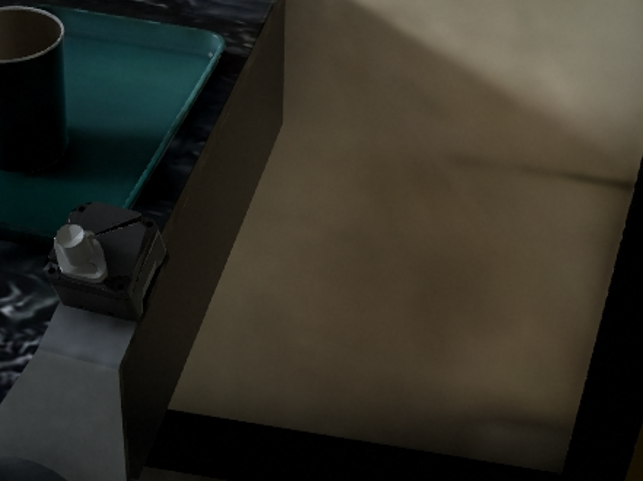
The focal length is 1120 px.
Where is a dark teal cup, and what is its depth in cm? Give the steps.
Position in the image: (25, 66)
Edges: (6, 7), (12, 173)
Apparent span = sqrt((12 - 6)^2 + (173 - 7)^2) = 166 px
True span: about 12.0 cm
Depth = focal length * true span / apparent span = 1120 * 12.0 / 166 = 81.0 cm
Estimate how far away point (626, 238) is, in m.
1.240
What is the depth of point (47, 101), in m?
0.784
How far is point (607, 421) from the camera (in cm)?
141.0
